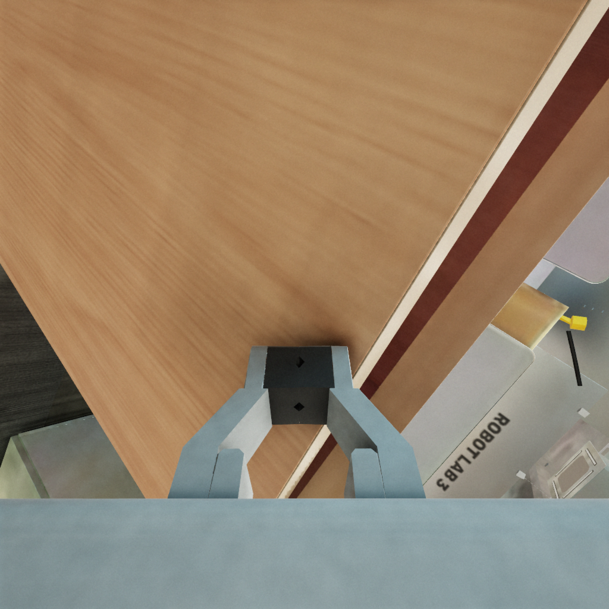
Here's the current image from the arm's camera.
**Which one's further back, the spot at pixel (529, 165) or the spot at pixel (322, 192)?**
The spot at pixel (529, 165)

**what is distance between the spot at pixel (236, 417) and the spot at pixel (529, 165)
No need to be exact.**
Around 53cm

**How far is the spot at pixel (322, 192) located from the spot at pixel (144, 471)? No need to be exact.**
Around 22cm

